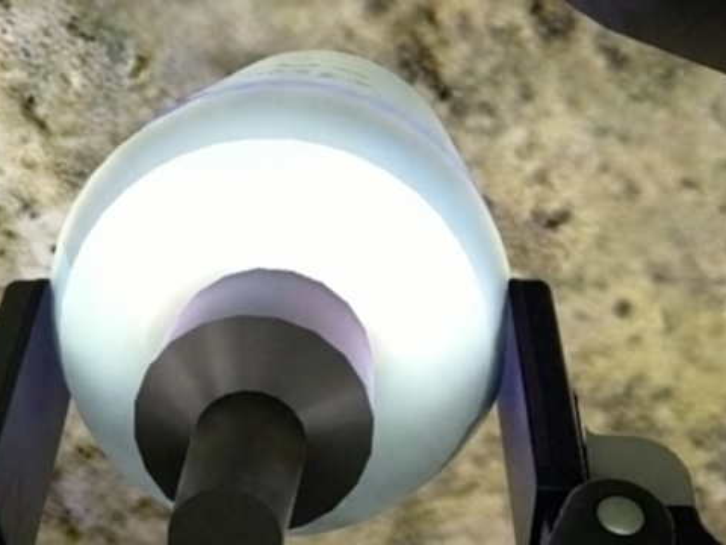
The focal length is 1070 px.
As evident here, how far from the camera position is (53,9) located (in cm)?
25.6

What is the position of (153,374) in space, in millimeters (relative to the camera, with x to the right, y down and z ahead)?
(-22, 11, 113)

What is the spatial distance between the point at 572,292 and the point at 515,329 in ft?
0.447

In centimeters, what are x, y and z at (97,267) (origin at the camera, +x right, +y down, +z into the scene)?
(-3.4, -0.1, 13.6)

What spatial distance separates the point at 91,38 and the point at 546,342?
0.532 feet

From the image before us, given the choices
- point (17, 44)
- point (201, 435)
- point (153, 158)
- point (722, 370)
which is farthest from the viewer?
point (722, 370)

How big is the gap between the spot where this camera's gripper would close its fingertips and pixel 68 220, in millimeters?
34

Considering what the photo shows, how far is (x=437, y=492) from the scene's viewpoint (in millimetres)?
287

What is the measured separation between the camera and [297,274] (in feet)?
0.424

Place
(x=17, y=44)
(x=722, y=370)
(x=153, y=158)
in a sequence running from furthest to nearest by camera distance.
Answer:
(x=722, y=370) > (x=17, y=44) > (x=153, y=158)

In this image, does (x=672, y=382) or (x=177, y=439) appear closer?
(x=177, y=439)

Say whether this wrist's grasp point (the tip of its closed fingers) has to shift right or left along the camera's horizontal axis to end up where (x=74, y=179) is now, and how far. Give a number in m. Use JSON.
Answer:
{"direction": "left", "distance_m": 0.060}

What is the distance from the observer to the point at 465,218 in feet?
0.461

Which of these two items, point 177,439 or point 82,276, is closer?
point 177,439

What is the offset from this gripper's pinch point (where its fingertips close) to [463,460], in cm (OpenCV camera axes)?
(3.9, 4.5, 12.4)

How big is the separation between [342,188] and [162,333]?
0.094 ft

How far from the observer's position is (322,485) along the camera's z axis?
11.5 cm

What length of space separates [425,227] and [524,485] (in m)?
0.034

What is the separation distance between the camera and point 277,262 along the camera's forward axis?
5.12 inches

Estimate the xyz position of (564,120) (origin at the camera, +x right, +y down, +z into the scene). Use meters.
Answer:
(0.049, -0.037, 0.262)

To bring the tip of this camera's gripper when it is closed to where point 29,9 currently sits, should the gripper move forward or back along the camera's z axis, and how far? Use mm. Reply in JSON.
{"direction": "forward", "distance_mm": 95}

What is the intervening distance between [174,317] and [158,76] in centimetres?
14.1

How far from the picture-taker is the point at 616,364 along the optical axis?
0.278 metres

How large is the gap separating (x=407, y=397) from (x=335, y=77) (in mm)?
56

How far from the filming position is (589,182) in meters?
0.266

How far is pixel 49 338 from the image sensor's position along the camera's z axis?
14.8cm

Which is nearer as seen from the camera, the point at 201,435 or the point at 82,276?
the point at 201,435
